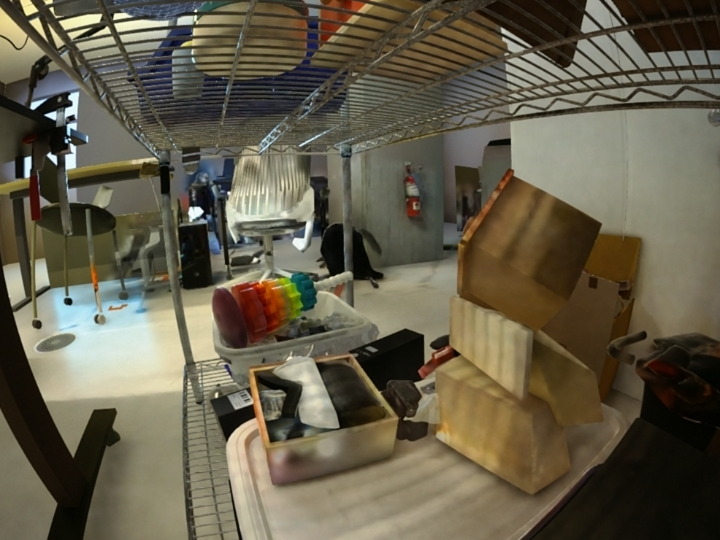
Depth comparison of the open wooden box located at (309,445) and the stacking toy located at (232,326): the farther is the stacking toy.
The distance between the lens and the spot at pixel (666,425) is 258 mm.
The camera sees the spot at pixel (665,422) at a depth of 260 mm.
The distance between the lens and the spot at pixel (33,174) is 364 mm.
